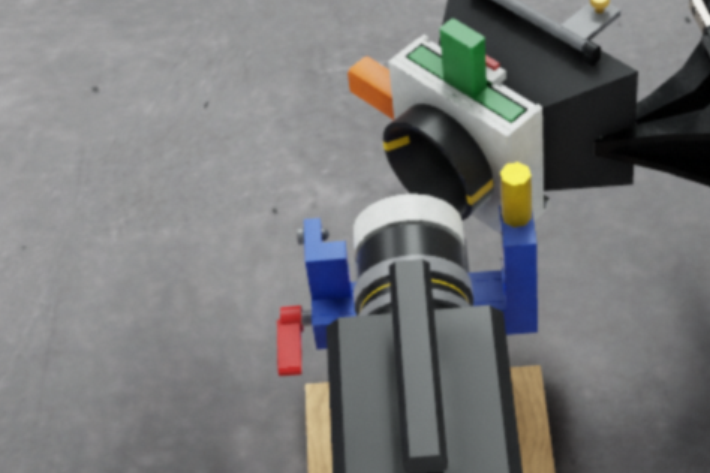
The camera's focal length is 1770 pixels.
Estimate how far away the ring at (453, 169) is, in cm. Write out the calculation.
Physical size ≈ 6.1 cm
Opposite edges: (395, 119), (481, 204)
Size in pixels = √((481 - 395)² + (204 - 119)²) = 121 px
Depth = focal length · physical size / size in pixels = 1770 · 6.1 / 121 = 89.2 cm
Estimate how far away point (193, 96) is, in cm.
115.8
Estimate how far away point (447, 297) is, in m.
0.819
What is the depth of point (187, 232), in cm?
108.8
